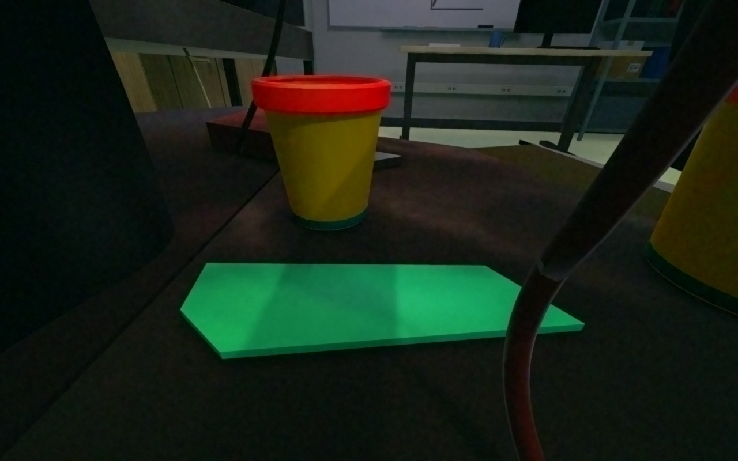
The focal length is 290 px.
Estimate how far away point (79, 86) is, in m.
0.084
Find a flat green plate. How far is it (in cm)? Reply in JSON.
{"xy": [349, 310], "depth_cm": 8.5}
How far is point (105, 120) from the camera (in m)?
0.091
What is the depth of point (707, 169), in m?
0.091
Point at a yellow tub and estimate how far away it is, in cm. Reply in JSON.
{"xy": [309, 144], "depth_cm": 10.5}
